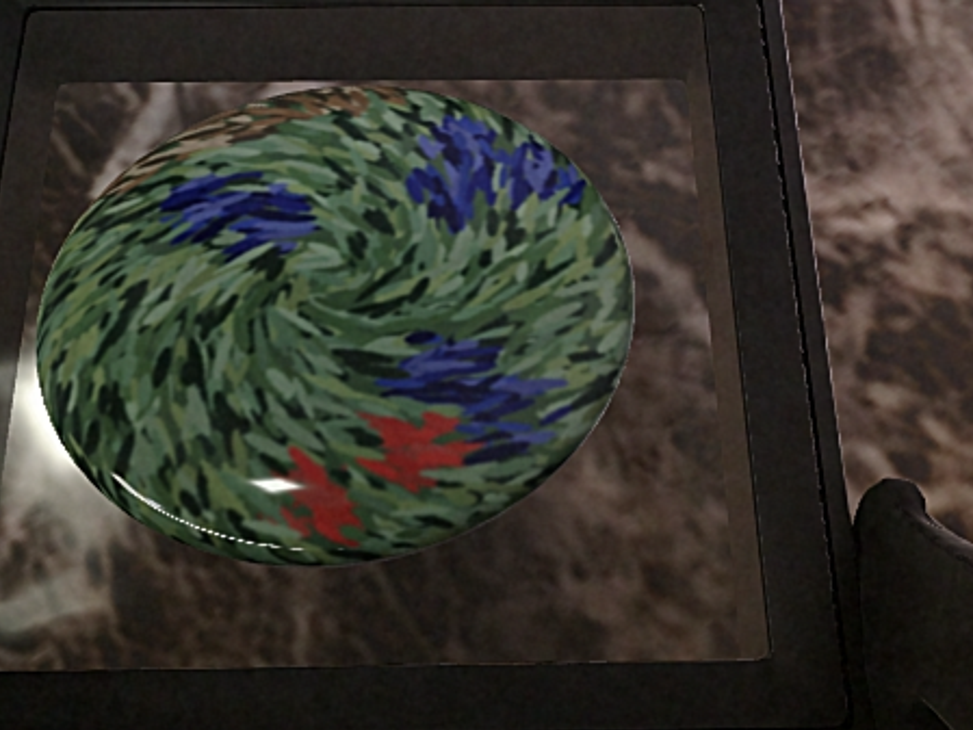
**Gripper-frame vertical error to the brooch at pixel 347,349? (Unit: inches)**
0.6 inches up

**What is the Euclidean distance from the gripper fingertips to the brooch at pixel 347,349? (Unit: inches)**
About 0.7 inches

